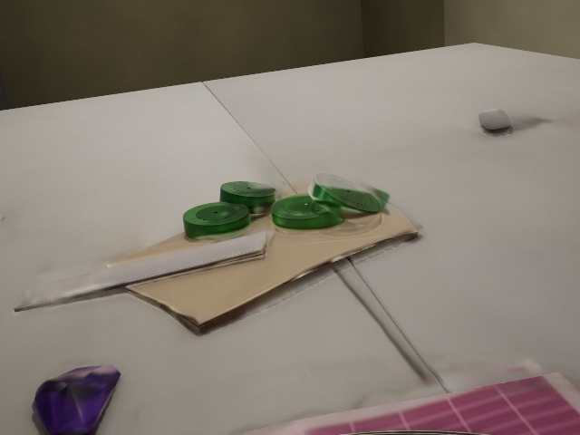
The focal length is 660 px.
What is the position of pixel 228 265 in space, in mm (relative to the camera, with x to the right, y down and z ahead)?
(-58, 45, 622)

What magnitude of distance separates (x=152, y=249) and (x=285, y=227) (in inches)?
5.51

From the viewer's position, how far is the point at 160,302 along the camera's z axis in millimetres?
569

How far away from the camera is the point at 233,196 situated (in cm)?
73.9

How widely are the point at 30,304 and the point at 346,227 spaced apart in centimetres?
31.3

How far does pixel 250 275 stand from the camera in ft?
1.95

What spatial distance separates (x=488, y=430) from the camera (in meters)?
0.37

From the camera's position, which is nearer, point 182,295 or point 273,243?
point 182,295

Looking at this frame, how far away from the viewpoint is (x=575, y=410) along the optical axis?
0.37 m

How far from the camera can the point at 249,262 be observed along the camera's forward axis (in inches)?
24.49

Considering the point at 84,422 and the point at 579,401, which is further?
the point at 84,422

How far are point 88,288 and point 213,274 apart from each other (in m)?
0.12

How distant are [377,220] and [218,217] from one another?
0.17 m

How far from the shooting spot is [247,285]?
574mm

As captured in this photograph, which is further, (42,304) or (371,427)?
(42,304)

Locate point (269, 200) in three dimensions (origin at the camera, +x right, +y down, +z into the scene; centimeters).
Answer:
(-2.3, -1.9, 74.9)

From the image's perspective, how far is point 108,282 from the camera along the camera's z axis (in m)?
0.61
